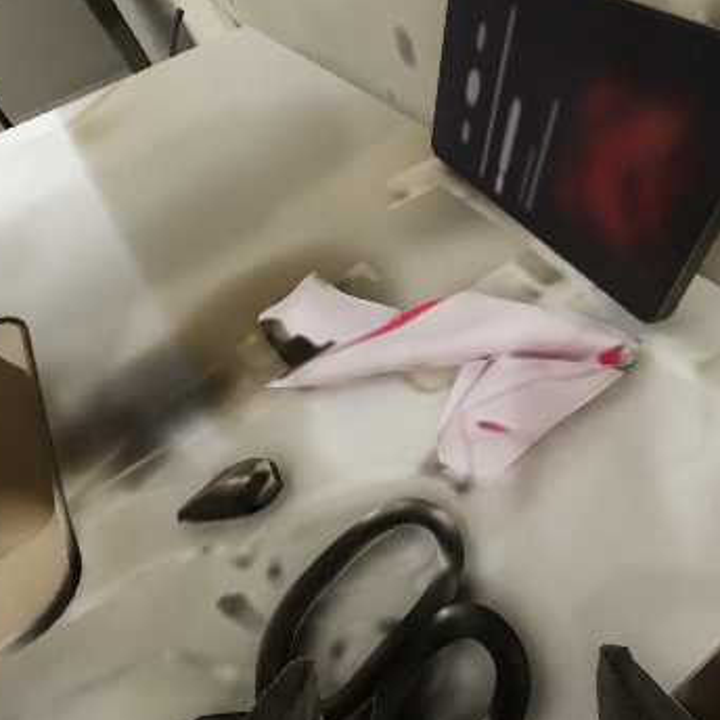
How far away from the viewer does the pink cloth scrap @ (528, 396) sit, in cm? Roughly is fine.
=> about 15 cm
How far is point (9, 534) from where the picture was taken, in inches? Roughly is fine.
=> about 8 in
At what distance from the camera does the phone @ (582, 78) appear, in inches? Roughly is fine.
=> about 6 in
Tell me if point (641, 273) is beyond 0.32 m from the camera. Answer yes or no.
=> no
